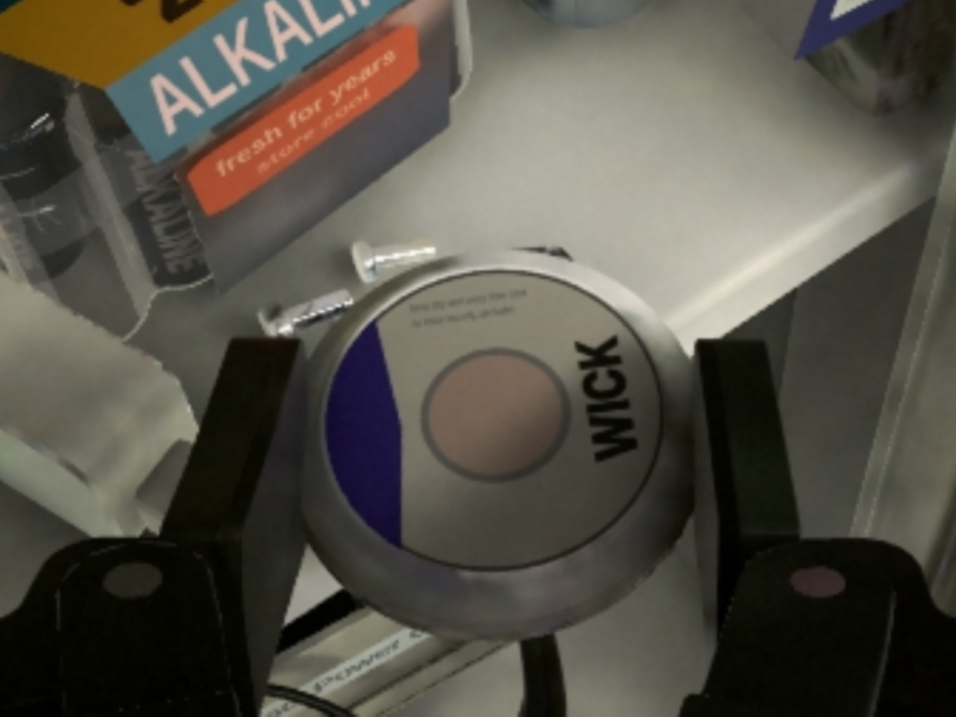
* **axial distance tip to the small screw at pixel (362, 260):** 6 cm
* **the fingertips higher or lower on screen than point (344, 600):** higher
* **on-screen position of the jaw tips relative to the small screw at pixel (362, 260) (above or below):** below
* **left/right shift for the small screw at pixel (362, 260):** left by 2 cm
